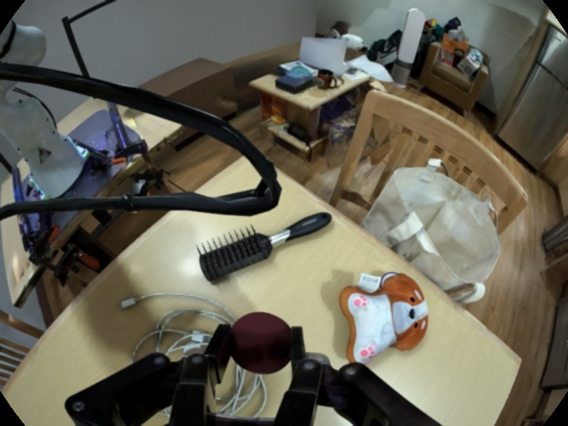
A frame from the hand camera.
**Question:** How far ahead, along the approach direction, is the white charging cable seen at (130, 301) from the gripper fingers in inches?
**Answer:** 6.3 inches

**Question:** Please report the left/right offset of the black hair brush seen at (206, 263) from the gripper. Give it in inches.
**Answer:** 4.1 inches to the left

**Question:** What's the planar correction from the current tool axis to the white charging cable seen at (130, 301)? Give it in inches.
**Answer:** 9.1 inches to the left, 2.7 inches down

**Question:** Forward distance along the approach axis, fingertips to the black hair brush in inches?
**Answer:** 7.9 inches

